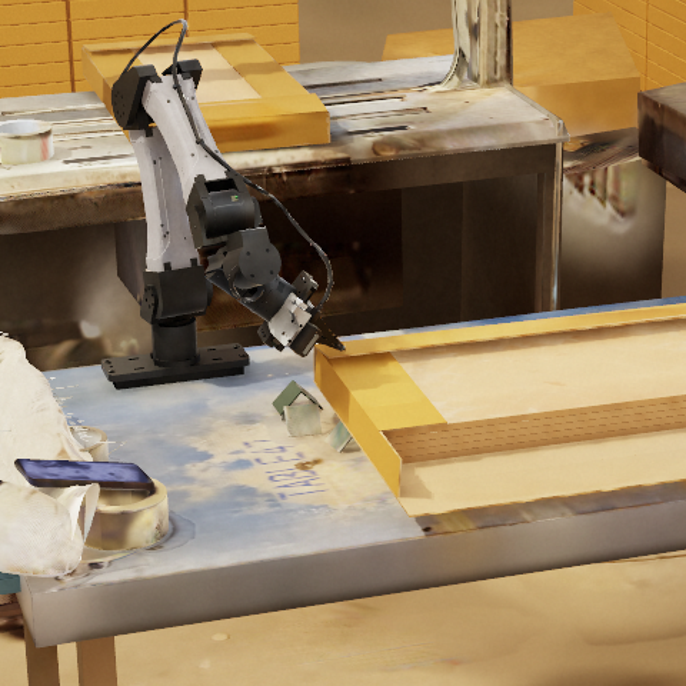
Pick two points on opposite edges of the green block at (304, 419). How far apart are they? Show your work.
Physical size: about 4.5 cm
Opposite edges: (285, 421), (320, 419)
Apparent size = sqrt((320 - 285)^2 + (421 - 419)^2) = 35 px
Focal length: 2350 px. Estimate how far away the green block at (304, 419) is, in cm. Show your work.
Depth = focal length * physical size / apparent size = 2350 * 4.5 / 35 = 302.1 cm
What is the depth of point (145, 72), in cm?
309.4
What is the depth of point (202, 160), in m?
3.039
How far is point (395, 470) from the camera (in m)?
2.807
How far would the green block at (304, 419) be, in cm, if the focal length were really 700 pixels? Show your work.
Depth = focal length * physical size / apparent size = 700 * 4.5 / 35 = 90.0 cm
